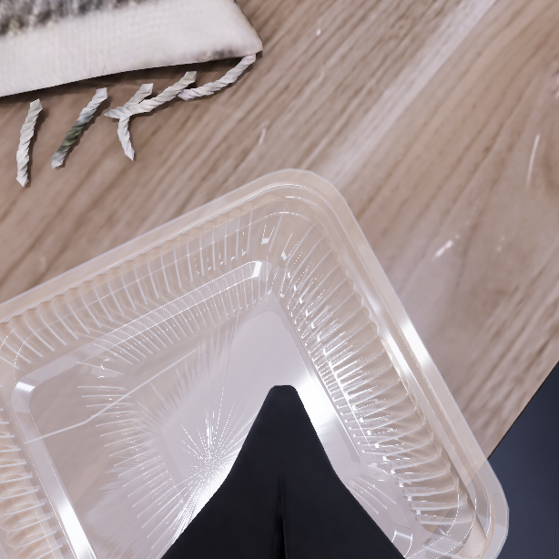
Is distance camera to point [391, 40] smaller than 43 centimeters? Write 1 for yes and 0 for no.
1

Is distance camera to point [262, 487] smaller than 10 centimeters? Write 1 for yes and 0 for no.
1

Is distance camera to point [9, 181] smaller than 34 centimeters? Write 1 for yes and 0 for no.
1

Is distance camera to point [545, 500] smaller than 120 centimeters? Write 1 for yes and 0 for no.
1

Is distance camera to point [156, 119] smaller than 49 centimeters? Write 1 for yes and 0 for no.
1

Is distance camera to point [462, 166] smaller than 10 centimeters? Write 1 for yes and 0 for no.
0

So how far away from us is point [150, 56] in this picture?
21 centimeters

